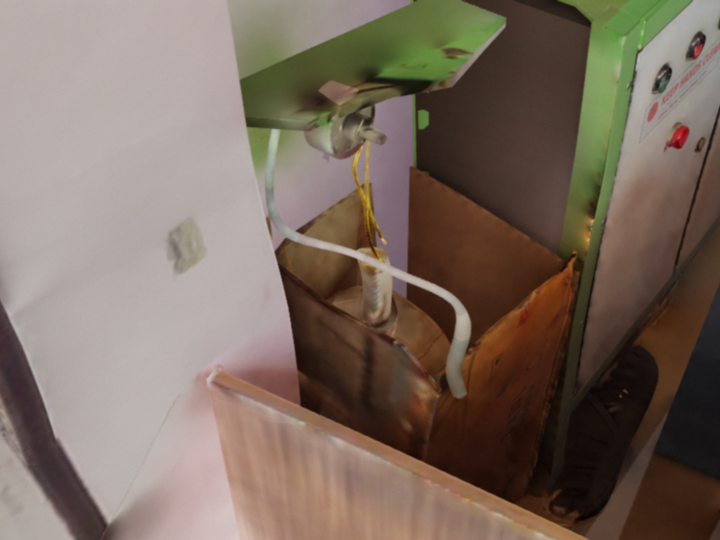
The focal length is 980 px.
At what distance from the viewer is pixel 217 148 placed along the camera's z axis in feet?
2.365

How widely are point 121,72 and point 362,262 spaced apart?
1.630 feet

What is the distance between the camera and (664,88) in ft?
3.554

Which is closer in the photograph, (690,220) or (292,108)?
(292,108)

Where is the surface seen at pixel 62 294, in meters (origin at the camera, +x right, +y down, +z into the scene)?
(-0.202, 0.017, 0.669)

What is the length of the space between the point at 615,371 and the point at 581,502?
26.2 centimetres

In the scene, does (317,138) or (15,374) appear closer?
(15,374)

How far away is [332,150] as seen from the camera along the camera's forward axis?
88.7 centimetres

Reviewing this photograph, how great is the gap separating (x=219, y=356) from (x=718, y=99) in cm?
81.5

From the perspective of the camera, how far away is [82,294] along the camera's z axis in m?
0.684

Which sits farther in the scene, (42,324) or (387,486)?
(387,486)

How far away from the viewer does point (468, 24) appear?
0.947 metres

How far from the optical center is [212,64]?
2.207 ft

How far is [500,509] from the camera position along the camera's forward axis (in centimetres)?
72.0

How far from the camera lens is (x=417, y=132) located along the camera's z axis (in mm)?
1258

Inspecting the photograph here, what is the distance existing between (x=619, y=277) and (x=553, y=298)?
21.4cm

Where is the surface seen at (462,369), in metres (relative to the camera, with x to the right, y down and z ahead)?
(0.114, 0.111, 1.079)
